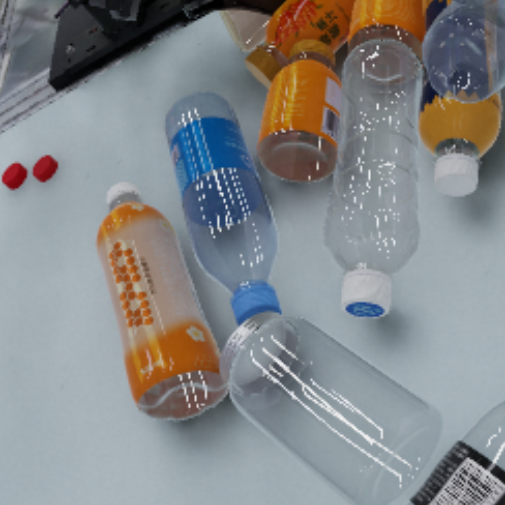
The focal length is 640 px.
measured distance the blue plastic bottle @ (x=241, y=247) to the orange plastic bottle @ (x=294, y=100): 12.1cm.
the blue plastic bottle @ (x=241, y=247) grasp width: 6.2cm.
range to the orange plastic bottle @ (x=294, y=100): 47.9cm.
the blue plastic bottle @ (x=241, y=247) depth from viewpoint: 43.5cm.
